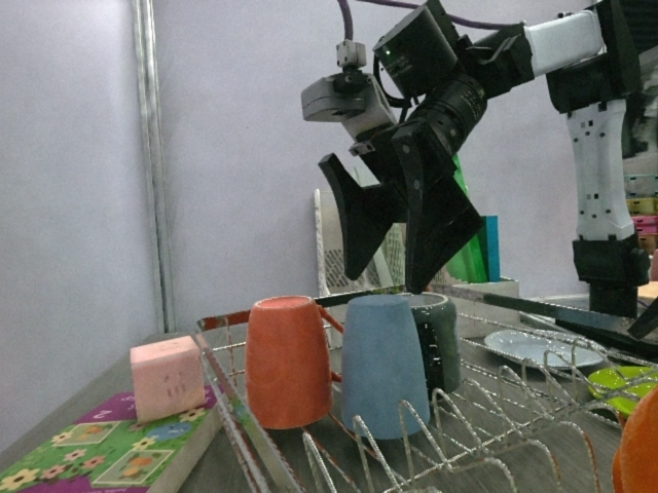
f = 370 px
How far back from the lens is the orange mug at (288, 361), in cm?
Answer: 31.7 cm
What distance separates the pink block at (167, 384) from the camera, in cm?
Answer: 35.3 cm
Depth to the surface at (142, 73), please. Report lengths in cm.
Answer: 75.0 cm
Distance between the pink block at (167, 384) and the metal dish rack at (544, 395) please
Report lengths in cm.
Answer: 36.1 cm
